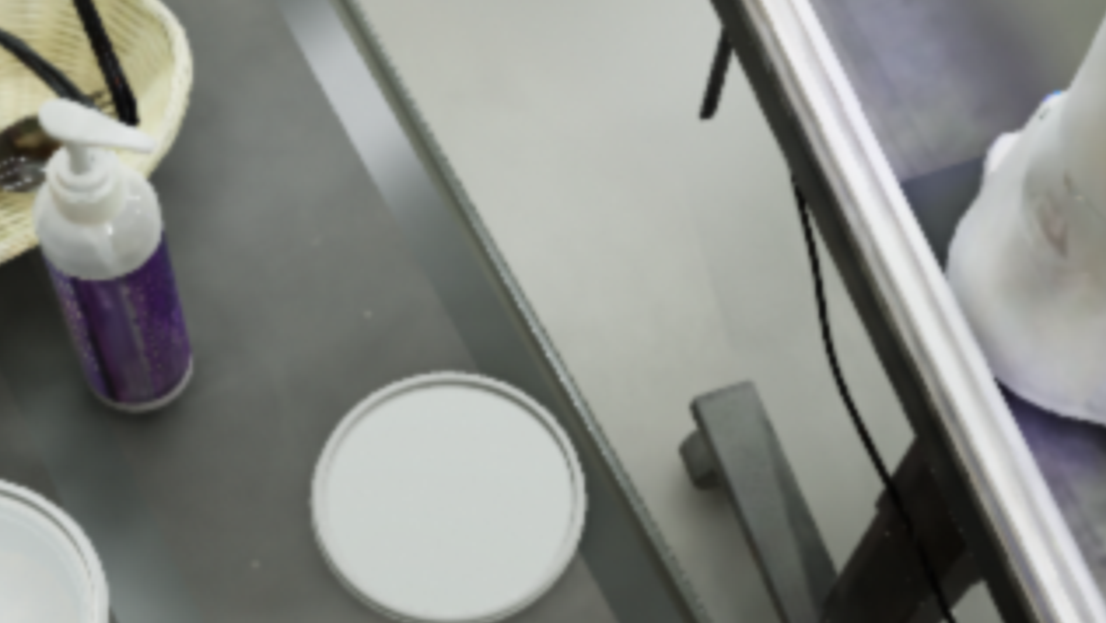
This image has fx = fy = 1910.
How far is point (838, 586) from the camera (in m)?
1.504
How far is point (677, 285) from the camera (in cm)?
186.8
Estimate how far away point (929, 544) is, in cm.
128.9
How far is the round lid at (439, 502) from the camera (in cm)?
85.0
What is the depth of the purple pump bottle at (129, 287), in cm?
73.8
